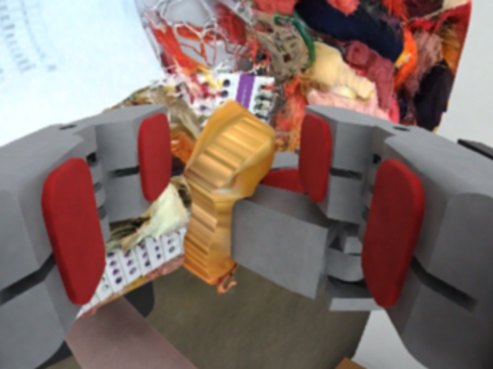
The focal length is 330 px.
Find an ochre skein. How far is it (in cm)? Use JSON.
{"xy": [212, 165], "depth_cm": 11.6}
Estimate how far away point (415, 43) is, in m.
0.535
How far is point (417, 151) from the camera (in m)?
0.060
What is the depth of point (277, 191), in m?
0.146
